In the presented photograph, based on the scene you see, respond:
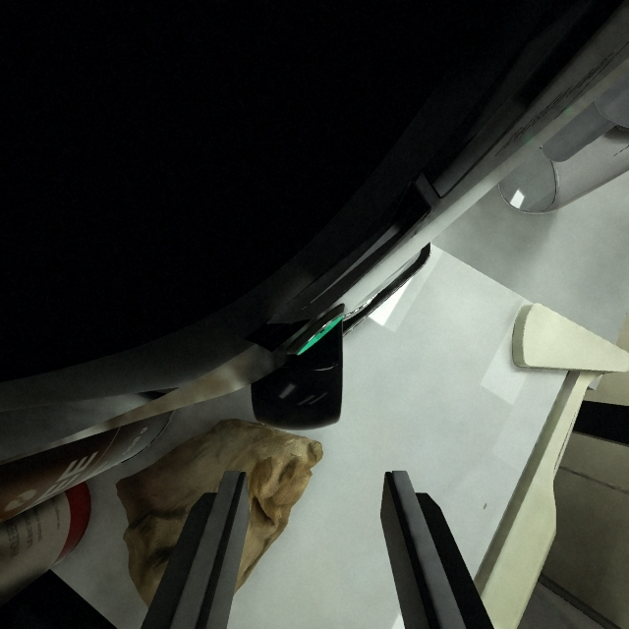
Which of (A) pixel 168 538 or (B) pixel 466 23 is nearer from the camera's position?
(B) pixel 466 23

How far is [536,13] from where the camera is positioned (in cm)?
1.4

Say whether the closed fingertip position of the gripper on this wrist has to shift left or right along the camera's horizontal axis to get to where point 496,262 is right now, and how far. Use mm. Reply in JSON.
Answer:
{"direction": "right", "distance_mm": 311}

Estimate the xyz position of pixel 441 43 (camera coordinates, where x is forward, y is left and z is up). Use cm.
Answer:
(6.4, -3.2, 6.8)

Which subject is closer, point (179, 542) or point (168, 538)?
point (179, 542)

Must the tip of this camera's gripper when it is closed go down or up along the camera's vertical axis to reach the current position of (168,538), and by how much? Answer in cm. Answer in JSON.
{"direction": "down", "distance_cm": 9.8}

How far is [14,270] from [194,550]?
0.240ft

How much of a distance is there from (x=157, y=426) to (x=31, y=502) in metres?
0.094

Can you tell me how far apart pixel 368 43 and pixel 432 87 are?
0.020 meters

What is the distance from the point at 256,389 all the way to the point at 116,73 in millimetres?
88

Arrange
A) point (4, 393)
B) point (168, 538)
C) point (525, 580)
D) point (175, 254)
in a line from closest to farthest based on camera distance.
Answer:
point (4, 393)
point (175, 254)
point (168, 538)
point (525, 580)

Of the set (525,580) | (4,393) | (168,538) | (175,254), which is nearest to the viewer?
(4,393)

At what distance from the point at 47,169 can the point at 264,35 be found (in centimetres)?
6.0

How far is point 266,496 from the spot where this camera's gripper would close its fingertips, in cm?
14.6

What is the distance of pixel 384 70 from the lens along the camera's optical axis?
0.063 meters

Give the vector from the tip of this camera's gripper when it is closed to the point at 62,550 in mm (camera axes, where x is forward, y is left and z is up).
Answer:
(135, 217, -146)

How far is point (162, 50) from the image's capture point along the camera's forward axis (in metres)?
0.063

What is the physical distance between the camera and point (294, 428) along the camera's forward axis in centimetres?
8.1

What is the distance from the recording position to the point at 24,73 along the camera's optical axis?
62 millimetres

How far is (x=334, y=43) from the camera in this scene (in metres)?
0.064

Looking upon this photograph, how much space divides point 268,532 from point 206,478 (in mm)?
66

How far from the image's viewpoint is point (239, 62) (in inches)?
2.47

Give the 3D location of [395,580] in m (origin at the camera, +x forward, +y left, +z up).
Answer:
(0.070, -0.022, -0.072)

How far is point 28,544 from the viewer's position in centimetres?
19.1

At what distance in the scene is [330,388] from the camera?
2.98 inches

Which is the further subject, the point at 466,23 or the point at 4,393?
the point at 466,23

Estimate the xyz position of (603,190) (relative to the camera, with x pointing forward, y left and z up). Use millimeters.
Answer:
(466, -526, 226)
